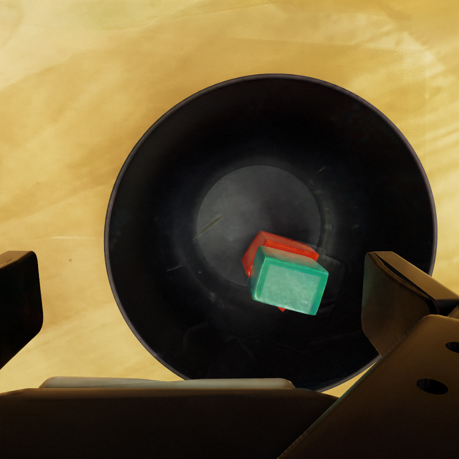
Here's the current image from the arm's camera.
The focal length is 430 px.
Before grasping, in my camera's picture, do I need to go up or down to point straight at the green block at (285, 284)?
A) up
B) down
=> B
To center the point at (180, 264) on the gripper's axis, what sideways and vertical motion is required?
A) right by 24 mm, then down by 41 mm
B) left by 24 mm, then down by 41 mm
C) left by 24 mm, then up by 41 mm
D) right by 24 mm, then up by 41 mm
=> B
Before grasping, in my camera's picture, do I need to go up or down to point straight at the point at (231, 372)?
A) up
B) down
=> B
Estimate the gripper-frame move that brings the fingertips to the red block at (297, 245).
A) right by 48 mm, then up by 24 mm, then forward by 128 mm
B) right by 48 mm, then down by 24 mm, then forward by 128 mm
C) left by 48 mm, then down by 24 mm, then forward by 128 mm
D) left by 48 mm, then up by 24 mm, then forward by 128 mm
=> B
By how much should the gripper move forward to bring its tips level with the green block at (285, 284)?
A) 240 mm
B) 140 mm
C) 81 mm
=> C
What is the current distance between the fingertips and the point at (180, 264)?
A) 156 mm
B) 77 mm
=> A
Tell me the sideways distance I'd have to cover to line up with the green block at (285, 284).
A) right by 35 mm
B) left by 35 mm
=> A
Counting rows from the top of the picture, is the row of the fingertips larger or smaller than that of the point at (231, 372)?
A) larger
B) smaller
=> B
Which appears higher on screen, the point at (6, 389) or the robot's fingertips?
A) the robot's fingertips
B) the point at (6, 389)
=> A
